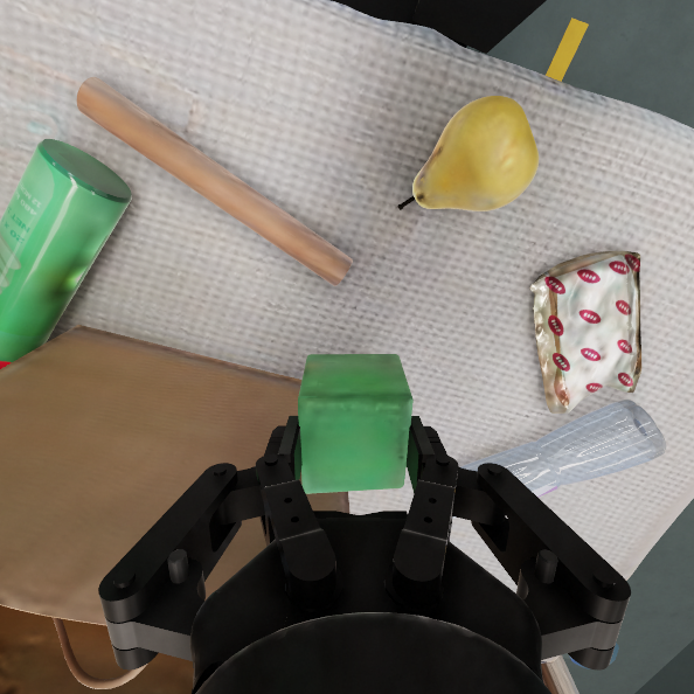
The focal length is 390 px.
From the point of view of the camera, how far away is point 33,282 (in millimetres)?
314

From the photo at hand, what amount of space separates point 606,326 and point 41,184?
1.583 feet

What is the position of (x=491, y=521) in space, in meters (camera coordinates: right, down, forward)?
(0.053, 0.065, 0.144)

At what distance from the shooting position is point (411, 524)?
111 mm

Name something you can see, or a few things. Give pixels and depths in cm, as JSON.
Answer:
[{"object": "brown wooden stick", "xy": [295, 240], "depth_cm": 33.6}, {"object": "yellow pear", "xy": [486, 127], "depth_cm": 27.0}, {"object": "clear bottle", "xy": [594, 449], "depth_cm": 39.4}, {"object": "green cylinder", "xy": [12, 289], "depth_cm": 31.3}, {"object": "green cube block", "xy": [334, 411], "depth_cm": 17.5}]

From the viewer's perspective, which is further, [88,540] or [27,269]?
[27,269]

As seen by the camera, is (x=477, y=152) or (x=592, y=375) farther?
(x=592, y=375)

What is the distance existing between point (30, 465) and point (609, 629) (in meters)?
0.304

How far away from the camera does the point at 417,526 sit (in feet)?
0.363

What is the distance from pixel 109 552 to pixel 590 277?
1.359ft

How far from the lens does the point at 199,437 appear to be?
30.2cm

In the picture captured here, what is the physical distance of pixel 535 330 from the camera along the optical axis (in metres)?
0.386

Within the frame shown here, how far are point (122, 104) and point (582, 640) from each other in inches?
15.90

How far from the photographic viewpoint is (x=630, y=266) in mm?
355

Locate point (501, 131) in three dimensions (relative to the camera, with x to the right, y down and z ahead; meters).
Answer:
(0.105, -0.146, 0.267)

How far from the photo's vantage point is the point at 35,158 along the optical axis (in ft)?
0.927

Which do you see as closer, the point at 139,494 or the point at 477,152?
the point at 139,494

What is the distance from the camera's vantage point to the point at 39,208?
28.9 cm
